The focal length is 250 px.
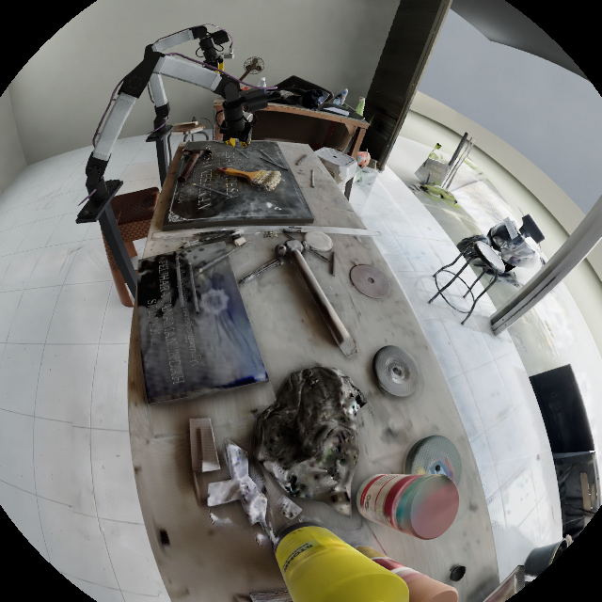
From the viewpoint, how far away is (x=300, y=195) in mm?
712

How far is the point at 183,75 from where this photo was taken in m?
0.39

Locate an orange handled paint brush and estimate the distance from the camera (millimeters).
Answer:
(272,180), 692 millimeters

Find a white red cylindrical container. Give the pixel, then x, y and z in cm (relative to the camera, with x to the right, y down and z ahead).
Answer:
(420, 504), at (13.4, 22.7, 19.1)

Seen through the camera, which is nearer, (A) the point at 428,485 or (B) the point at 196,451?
(A) the point at 428,485

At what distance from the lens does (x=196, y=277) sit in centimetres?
46.5

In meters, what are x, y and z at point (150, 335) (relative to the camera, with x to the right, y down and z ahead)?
(-0.261, 0.059, 0.377)

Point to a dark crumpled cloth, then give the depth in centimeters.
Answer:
(324, 401), 37.3 centimeters

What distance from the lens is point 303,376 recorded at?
1.310ft

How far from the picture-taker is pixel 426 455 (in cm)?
34.6

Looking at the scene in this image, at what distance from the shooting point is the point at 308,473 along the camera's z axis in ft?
0.99

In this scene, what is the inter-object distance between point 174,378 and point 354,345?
31.5 centimetres

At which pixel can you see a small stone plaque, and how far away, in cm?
[172, 372], 35.3 cm

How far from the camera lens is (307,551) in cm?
17.2

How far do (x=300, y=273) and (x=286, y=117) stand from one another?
2463mm

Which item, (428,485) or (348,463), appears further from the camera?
(348,463)

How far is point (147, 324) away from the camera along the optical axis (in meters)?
0.39

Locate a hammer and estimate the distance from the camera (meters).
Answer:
[337,326], 0.462 meters

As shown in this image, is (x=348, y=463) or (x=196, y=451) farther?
(x=348, y=463)

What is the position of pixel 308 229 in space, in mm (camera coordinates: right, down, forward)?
(19, -190, 645)

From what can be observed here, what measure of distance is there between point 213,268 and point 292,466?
0.39m

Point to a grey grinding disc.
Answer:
(388,378)

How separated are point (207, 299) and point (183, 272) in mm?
87
